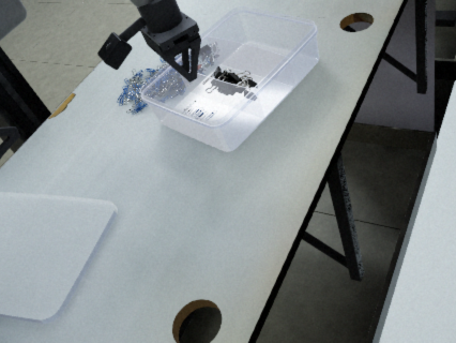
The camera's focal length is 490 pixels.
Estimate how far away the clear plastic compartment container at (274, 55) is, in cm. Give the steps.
Actual size ≈ 29.6 cm
Edge pixels: (176, 130), (290, 16)
Size in pixels = sqrt((290 - 176)^2 + (130 - 16)^2) = 161 px
Distance = focal length * actual size / size in pixels = 490 * 29.6 / 161 = 90.1 cm
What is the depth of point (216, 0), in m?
1.140
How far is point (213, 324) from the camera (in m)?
1.426
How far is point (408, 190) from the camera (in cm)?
157.5
